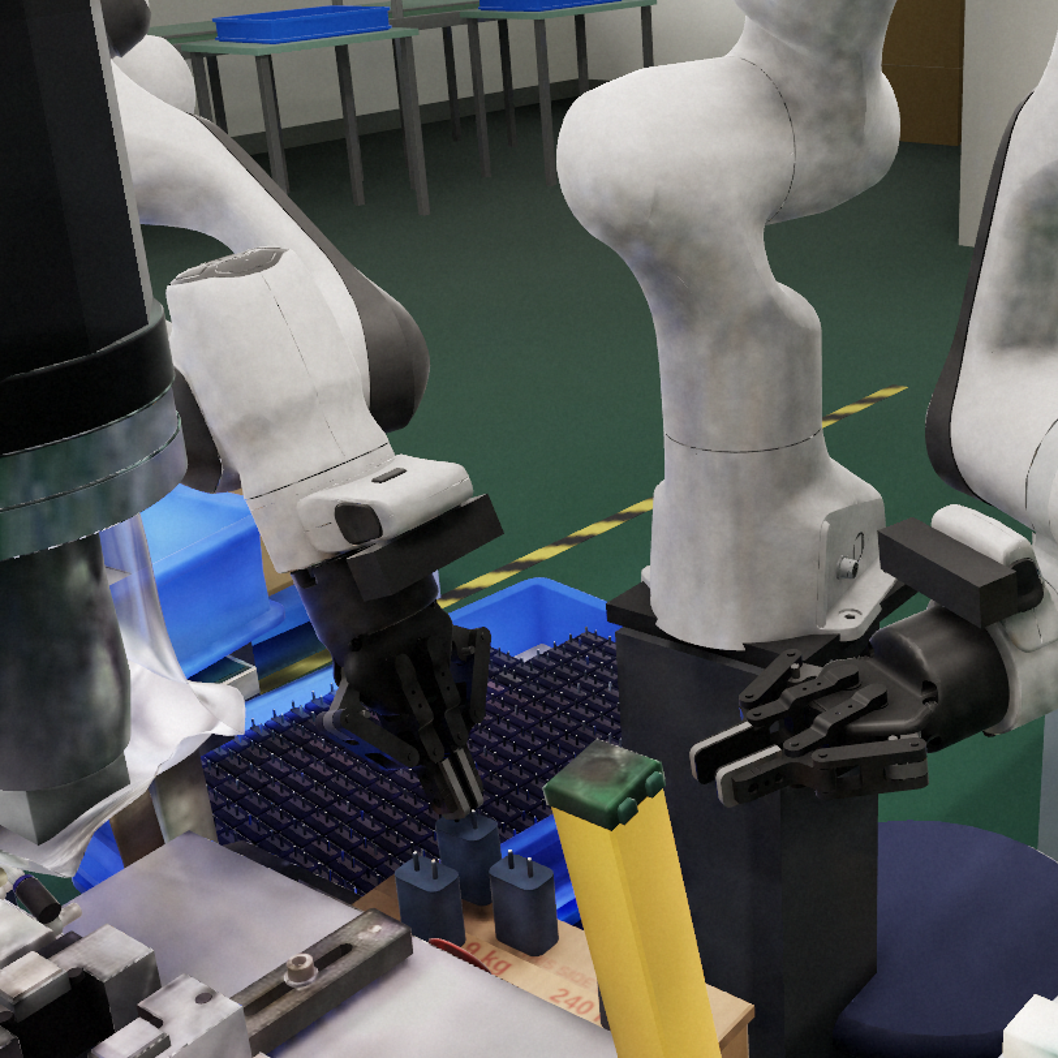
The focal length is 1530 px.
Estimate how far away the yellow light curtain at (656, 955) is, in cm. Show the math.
Actual size ~ 4.1 cm
Edges: (595, 971), (696, 946)
Size in pixels = sqrt((696 - 595)**2 + (971 - 946)**2) = 104 px
Distance from the camera = focal length * actual size / size in pixels = 1530 * 4.1 / 104 = 60.3 cm
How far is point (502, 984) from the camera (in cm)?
75.6
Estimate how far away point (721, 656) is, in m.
1.070
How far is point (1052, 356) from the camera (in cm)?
90.6
